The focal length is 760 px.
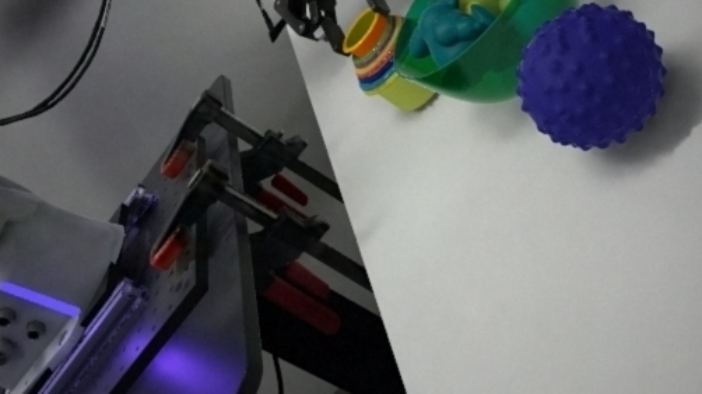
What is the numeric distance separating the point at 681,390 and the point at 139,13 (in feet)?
3.666

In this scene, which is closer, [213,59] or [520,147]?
[520,147]

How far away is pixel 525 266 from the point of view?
48.7 centimetres

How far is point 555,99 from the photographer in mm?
434

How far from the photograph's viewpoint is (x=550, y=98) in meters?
0.436

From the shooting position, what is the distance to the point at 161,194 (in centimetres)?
85.8

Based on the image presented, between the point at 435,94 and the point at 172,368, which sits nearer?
the point at 172,368

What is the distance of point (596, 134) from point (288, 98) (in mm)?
989

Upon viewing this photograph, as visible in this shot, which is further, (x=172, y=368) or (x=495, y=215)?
(x=172, y=368)

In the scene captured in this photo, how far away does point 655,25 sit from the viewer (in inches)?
19.91

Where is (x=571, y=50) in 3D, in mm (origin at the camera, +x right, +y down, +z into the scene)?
(123, -82, 426)

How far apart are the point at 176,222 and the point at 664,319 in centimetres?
40.0

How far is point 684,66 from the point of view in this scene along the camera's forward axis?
0.464 metres

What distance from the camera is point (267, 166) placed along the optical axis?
2.710ft

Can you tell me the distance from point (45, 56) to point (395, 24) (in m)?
0.813

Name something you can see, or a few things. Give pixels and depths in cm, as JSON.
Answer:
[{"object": "orange small stacking cup", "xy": [369, 18], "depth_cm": 71.7}, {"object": "purple ball", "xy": [614, 74], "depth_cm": 41.8}]

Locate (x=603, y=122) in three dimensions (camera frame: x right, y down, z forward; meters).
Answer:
(0.142, -0.042, 0.429)

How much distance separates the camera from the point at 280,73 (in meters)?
1.358
